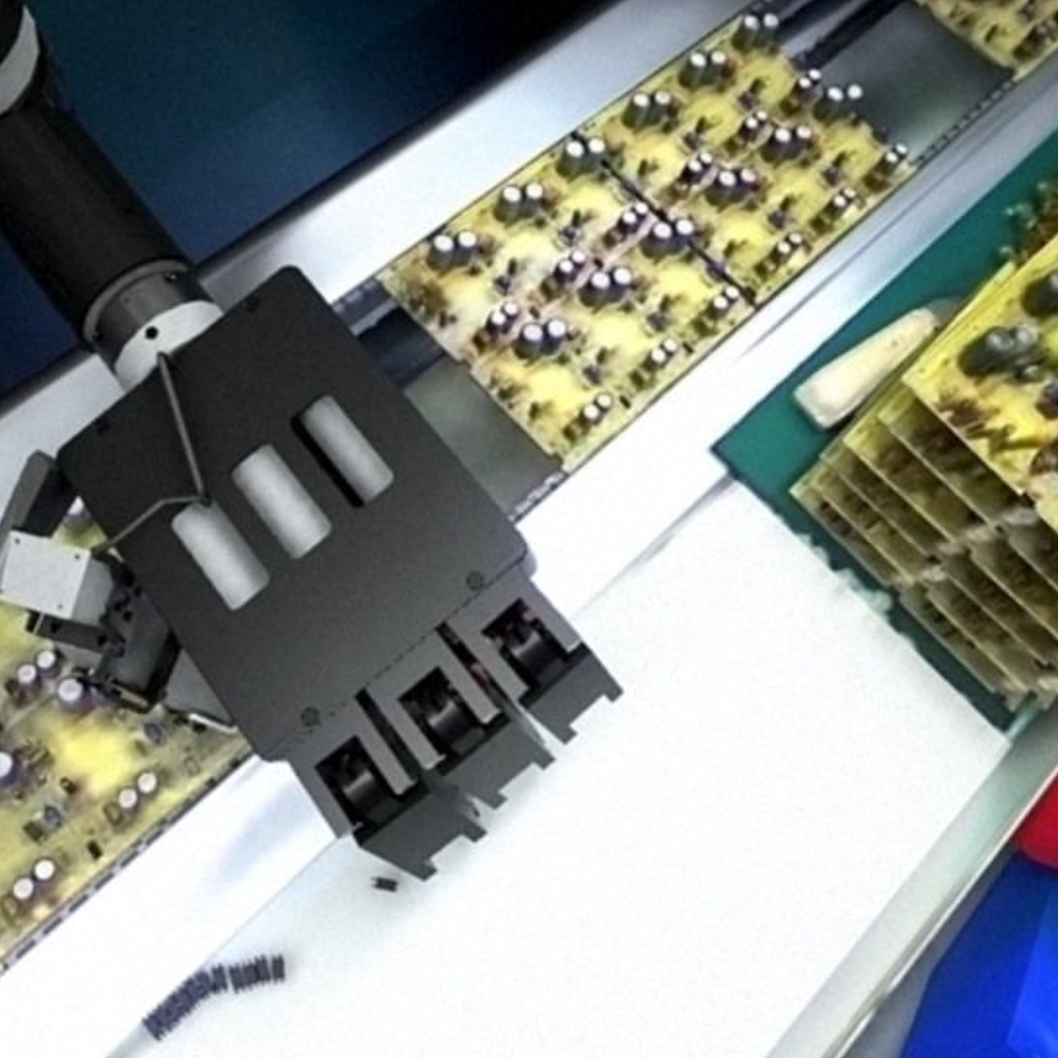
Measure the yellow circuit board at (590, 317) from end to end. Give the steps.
Real size ≈ 14.6 cm
Edges: (485, 196), (659, 396)
Apparent size = √((659 − 485)² + (396 − 196)²) = 265 px
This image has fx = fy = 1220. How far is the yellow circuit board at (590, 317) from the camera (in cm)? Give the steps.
Depth = focal length × real size ÷ apparent size = 1220 × 14.6 ÷ 265 = 67.2 cm
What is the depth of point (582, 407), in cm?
62.4
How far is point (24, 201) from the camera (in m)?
0.440
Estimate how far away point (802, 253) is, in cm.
68.7
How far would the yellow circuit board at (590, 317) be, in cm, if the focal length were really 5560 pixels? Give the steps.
Depth = focal length × real size ÷ apparent size = 5560 × 14.6 ÷ 265 = 306.3 cm
